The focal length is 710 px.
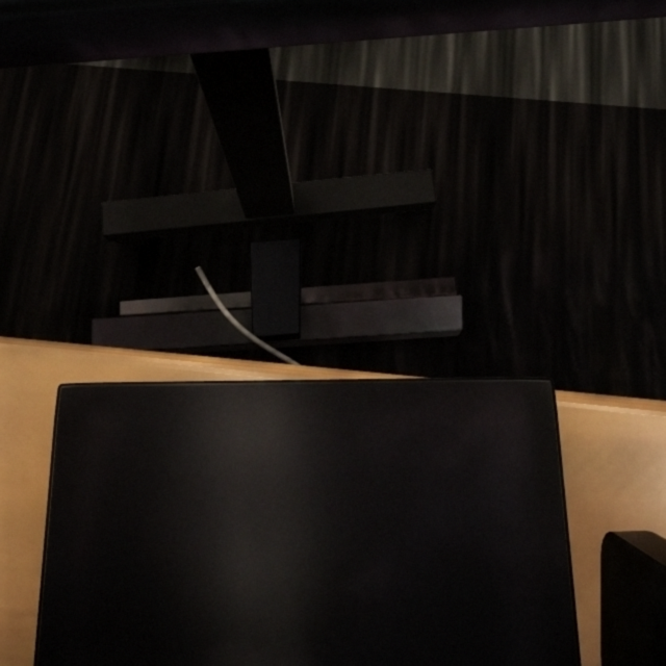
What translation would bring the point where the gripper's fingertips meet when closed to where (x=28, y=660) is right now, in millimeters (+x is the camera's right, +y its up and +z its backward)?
(-58, -31, -36)

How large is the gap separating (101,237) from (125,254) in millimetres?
53

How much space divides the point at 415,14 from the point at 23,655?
191mm

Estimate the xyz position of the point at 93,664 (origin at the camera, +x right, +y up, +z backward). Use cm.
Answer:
(-2.9, -4.0, -8.5)

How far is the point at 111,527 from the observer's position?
89 millimetres

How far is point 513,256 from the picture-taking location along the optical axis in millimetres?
1222

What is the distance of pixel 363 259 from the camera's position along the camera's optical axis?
4.012 feet

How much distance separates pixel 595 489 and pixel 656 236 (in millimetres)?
1199

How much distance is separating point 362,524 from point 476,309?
1137mm

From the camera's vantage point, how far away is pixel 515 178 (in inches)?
49.49

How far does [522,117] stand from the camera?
1.286 m

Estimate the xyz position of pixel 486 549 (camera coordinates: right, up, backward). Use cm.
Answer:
(1.9, -2.7, -8.9)

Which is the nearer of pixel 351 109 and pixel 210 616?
pixel 210 616

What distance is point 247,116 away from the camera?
33.02 inches

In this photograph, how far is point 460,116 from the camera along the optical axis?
4.224 ft

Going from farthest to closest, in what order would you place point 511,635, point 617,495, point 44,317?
point 44,317, point 617,495, point 511,635

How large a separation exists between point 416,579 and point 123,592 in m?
0.036

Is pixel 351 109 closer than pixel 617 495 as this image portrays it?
No

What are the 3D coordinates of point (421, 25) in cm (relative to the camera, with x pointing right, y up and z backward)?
(2.6, 9.1, -21.1)

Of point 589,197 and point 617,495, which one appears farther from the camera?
point 589,197

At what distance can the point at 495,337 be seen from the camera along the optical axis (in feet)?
3.898

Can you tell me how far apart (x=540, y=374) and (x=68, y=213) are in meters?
0.853

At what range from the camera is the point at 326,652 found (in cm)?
8.6

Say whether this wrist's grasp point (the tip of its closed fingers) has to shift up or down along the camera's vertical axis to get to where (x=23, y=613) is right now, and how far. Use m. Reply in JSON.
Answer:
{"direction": "down", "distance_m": 0.022}

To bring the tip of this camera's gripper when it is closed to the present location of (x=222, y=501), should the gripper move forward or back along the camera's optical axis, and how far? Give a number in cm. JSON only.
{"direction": "back", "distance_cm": 2.2}

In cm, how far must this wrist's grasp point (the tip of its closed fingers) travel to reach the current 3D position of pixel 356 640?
2.7

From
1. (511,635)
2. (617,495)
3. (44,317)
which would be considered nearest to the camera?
(511,635)
